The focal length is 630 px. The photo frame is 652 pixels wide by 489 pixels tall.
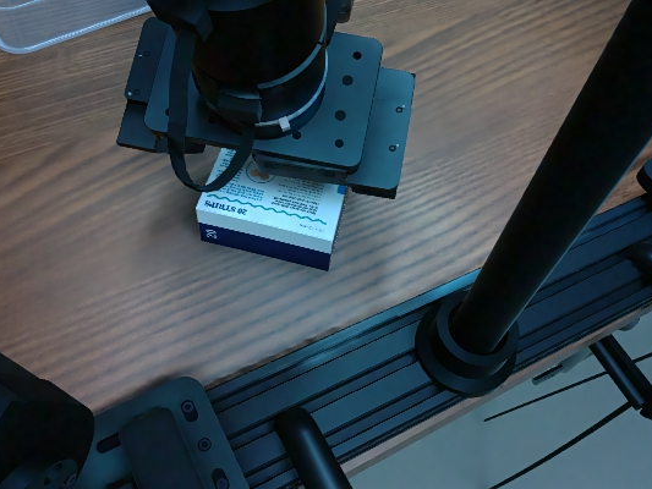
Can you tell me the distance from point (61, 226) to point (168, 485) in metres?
0.19

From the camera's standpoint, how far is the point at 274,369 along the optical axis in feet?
1.07

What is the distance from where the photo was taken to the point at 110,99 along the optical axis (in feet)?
1.45

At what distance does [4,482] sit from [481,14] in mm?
491

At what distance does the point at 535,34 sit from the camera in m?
0.52

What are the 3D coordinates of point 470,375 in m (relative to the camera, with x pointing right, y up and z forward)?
(0.073, -0.067, 0.320)

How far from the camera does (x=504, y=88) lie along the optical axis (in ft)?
1.58

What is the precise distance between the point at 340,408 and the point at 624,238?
209 mm

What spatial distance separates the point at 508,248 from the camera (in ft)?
0.81

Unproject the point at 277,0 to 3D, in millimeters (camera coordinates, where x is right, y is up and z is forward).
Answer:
(-14, 72, 187)

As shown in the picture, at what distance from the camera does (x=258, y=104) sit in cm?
24.4

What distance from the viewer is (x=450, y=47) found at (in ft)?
1.64

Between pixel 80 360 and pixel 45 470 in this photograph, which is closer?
pixel 45 470

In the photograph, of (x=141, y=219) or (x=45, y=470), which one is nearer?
(x=45, y=470)

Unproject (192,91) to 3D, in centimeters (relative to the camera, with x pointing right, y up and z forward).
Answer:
(-6.2, 7.1, 29.2)

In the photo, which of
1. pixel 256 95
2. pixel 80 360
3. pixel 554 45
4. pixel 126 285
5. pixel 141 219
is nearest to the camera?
pixel 256 95

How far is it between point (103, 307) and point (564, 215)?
25.7cm

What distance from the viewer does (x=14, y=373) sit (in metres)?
0.17

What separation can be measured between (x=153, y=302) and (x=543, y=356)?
225 mm

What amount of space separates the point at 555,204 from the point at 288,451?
0.550 ft

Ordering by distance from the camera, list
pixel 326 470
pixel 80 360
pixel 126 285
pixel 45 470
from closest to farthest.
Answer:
pixel 45 470, pixel 326 470, pixel 80 360, pixel 126 285

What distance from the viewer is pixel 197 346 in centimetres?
35.2

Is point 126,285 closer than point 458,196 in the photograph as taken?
Yes
